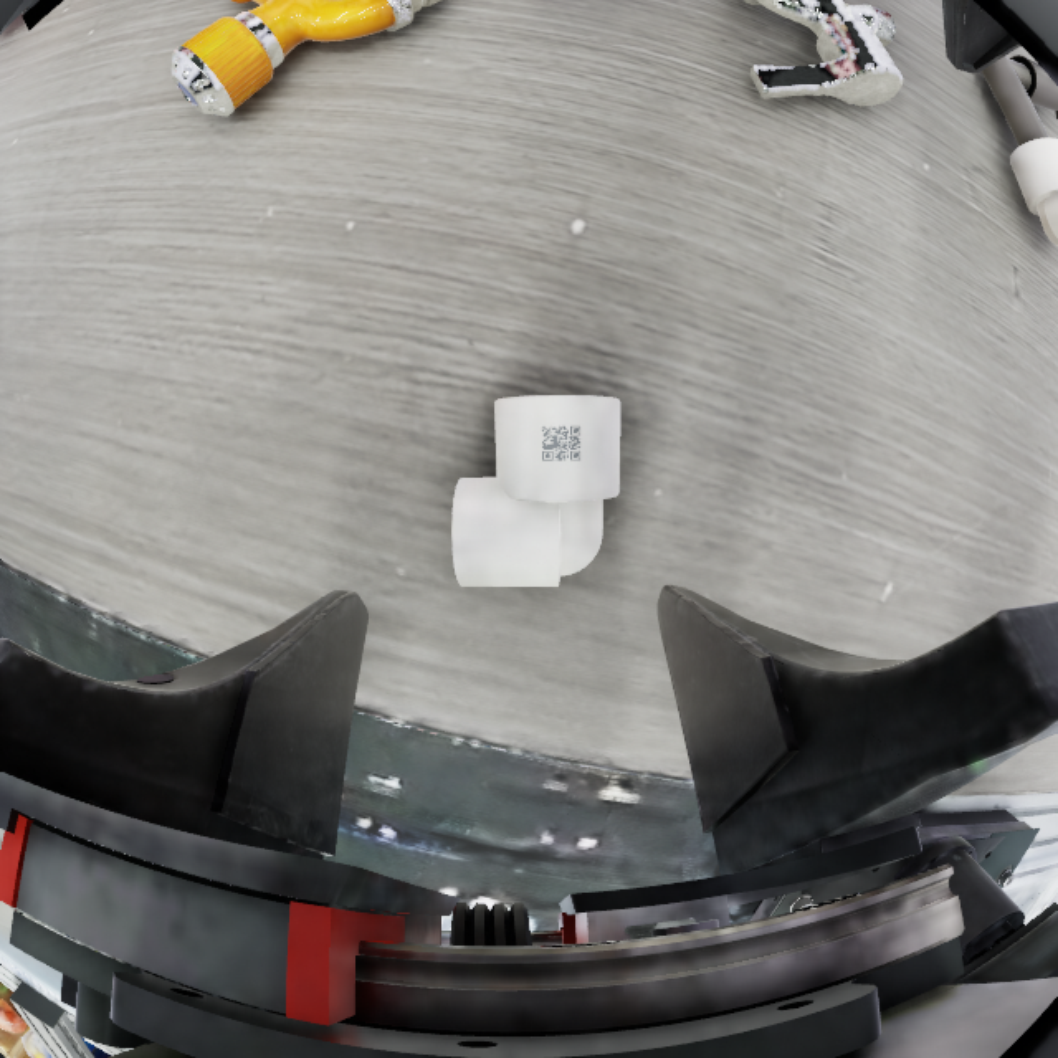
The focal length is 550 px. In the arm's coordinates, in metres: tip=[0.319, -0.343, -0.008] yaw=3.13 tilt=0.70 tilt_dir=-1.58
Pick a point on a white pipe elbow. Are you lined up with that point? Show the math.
White pipe elbow: pixel (490, 541)
Going straight down, the gripper lands at: (509, 570)
Gap right in the image ≈ -0.005 m
Gap up in the image ≈ 0.009 m
Image right, in the arm's axes = (cos(yaw), sin(yaw)) = (cos(3.13), sin(3.13)) = (-1.000, 0.012)
Image up, in the arm's axes = (-sin(yaw), cos(yaw)) = (-0.012, -1.000)
Move = gap right × image right + gap up × image up = -0.005 × (-1.000, 0.012) + 0.009 × (-0.012, -1.000) = (0.005, -0.009) m
Target = tip + move = (0.319, -0.343) + (0.005, -0.009) = (0.324, -0.352) m
Distance to move = √(0.005² + (-0.009)²) = 0.010 m
Lined up (within 0.02 m)? 0.010 < 0.02, so yes
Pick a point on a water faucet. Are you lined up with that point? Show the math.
Water faucet: pixel (845, 57)
Going straight down, the gripper lands at: (509, 570)
Gap right in the image ≈ 0.137 m
Gap up in the image ≈ 0.199 m
Image right, in the arm's axes = (cos(yaw), sin(yaw)) = (cos(3.13), sin(3.13)) = (-1.000, 0.012)
Image up, in the arm's axes = (-sin(yaw), cos(yaw)) = (-0.012, -1.000)
Move = gap right × image right + gap up × image up = 0.137 × (-1.000, 0.012) + 0.199 × (-0.012, -1.000) = (-0.139, -0.197) m
Target = tip + move = (0.319, -0.343) + (-0.139, -0.197) = (0.180, -0.540) m
Distance to move = √((-0.139)² + (-0.197)²) = 0.241 m
Lined up (within 0.02 m)? 0.241 ≥ 0.02, so no
